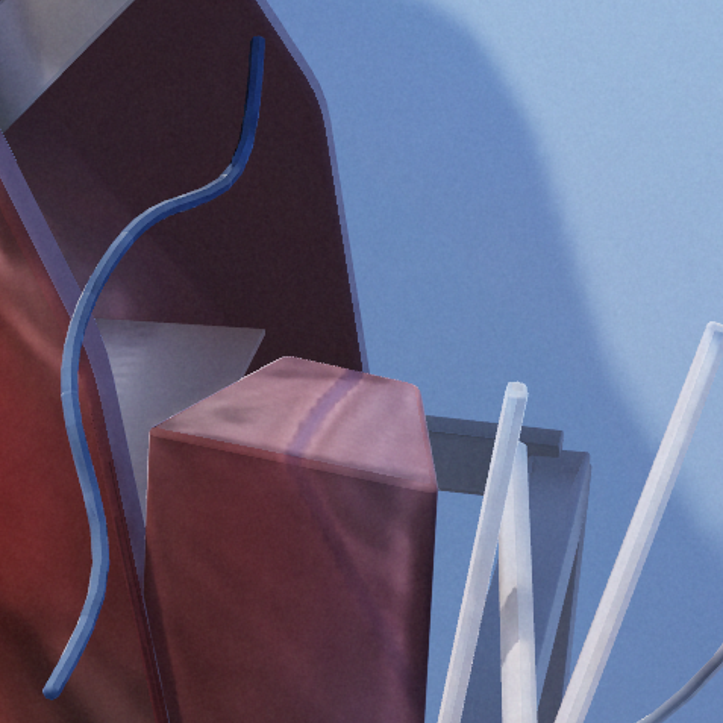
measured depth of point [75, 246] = 1.91 metres
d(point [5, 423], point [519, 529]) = 0.25 metres
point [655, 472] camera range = 1.29 metres
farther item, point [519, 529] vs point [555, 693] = point [555, 693]
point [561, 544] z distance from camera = 1.79 metres
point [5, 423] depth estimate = 1.40 metres
